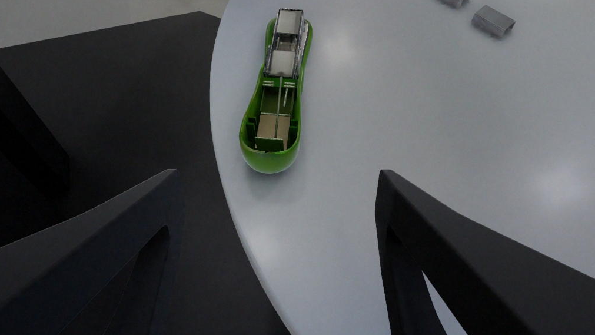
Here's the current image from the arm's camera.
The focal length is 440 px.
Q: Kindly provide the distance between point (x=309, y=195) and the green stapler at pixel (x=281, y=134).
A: Around 30 millimeters.
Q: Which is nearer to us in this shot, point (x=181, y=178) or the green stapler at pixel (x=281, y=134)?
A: Going with the green stapler at pixel (x=281, y=134).
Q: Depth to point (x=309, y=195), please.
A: Around 198 millimeters.
